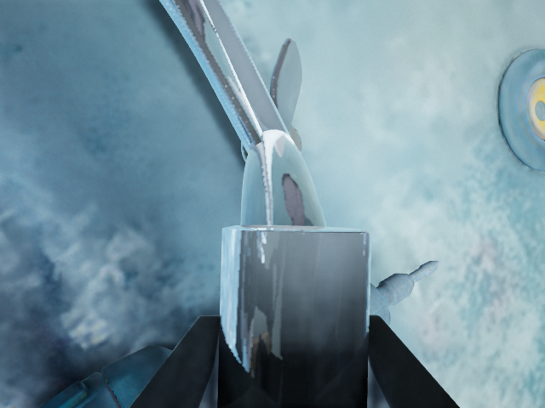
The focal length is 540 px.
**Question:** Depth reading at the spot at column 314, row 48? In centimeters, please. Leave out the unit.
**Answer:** 33.1

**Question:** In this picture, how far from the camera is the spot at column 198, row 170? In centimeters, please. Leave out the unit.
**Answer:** 29.2

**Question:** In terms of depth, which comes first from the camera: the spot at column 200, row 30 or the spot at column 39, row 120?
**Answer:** spot at column 200, row 30

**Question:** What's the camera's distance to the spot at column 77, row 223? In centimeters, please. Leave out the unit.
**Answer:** 26.1

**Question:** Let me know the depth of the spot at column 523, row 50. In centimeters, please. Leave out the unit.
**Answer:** 42.2

